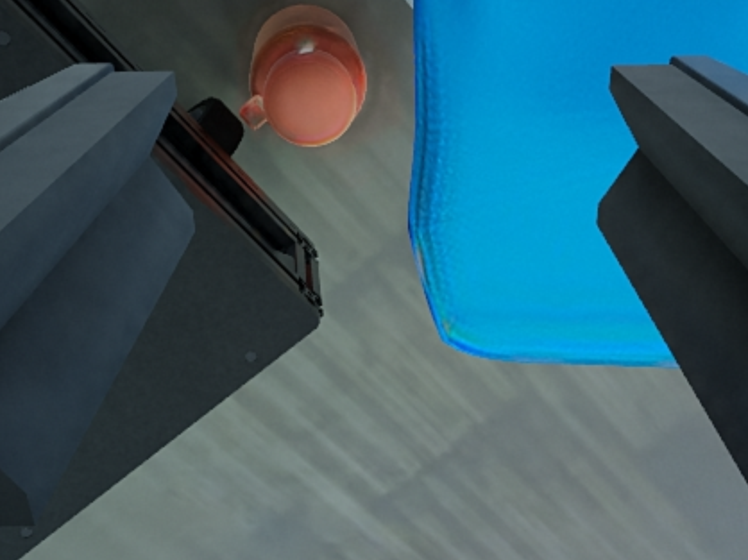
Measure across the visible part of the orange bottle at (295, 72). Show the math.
Physical span ≈ 11.5 cm
Endpoints: (250, 63), (366, 88)
Span in the image = √((366 − 250)² + (88 − 63)²) = 119 px
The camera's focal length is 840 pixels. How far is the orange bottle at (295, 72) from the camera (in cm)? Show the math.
Distance = focal length × physical span ÷ span in the image = 840 × 11.5 ÷ 119 = 81.2 cm
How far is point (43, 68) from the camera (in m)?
0.522
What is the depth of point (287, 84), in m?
0.752
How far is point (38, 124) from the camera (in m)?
0.080
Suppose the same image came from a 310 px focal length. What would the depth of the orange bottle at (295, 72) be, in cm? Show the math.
Distance = focal length × physical span ÷ span in the image = 310 × 11.5 ÷ 119 = 30.0 cm
